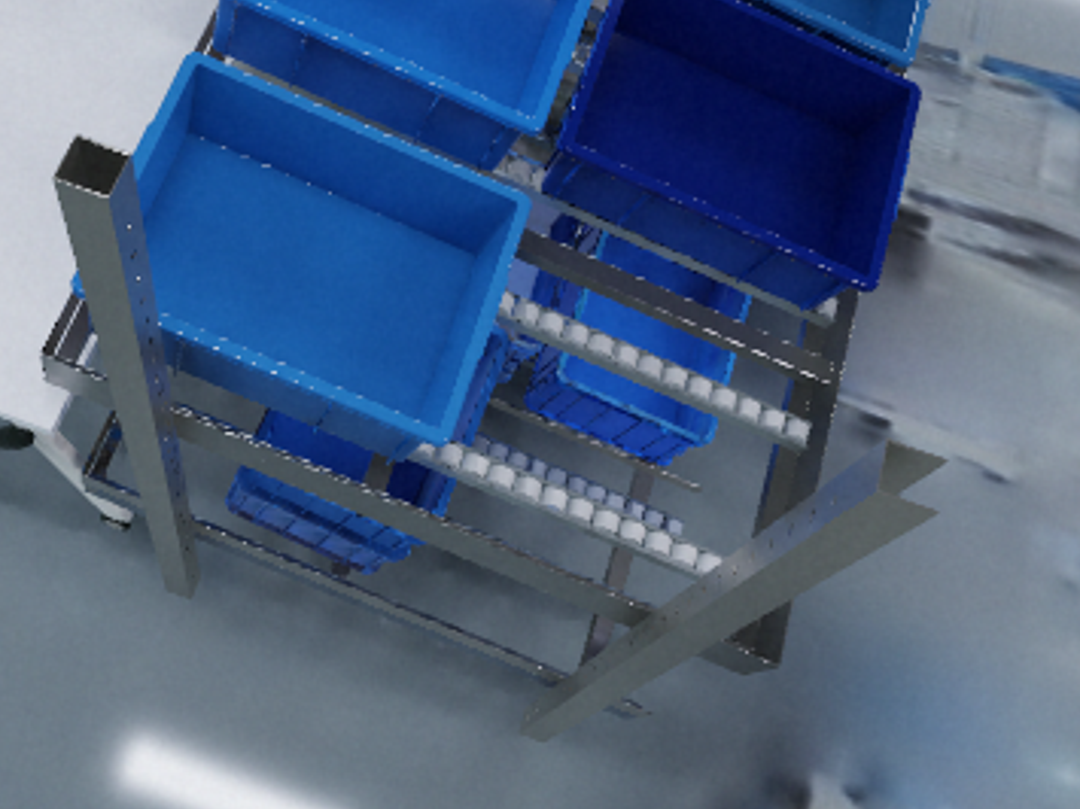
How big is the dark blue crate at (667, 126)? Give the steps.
Real size ≈ 48.2 cm
Opposite edges: (581, 70), (897, 209)
Size in pixels = √((897 − 581)² + (209 − 70)²) = 345 px
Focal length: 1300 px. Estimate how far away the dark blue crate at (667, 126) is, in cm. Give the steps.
Distance = focal length × real size / size in pixels = 1300 × 48.2 / 345 = 181.6 cm
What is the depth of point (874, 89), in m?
1.92
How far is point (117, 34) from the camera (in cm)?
201.3
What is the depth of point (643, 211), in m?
1.82
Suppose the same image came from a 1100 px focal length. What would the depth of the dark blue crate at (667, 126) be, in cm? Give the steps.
Distance = focal length × real size / size in pixels = 1100 × 48.2 / 345 = 153.7 cm
